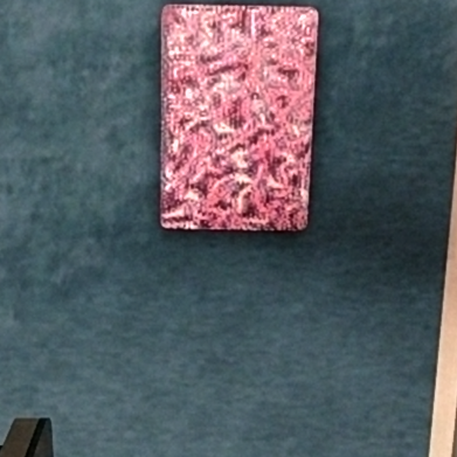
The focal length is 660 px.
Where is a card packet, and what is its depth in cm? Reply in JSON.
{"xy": [242, 70], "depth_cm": 25.0}
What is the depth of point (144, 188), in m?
0.267
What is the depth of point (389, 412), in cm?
28.7
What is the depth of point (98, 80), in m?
0.258
